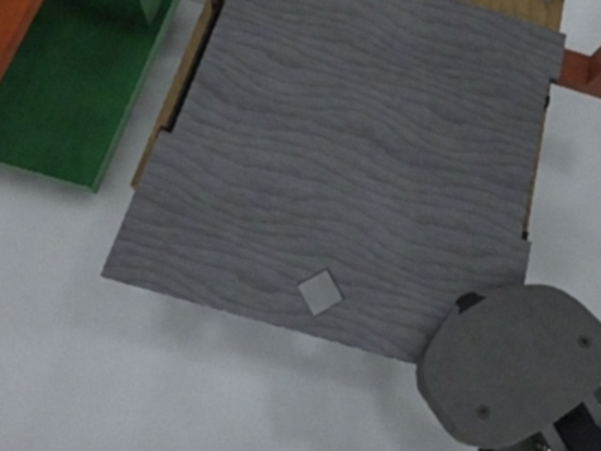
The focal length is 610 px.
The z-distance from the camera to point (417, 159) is twenty-two centimetres.
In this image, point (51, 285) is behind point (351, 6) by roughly seven centimetres.
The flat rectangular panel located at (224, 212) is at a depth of twenty-one centimetres.
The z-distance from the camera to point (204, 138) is twenty-one centimetres.
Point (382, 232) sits twenty-one centimetres from the camera.
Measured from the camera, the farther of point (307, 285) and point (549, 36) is point (307, 285).
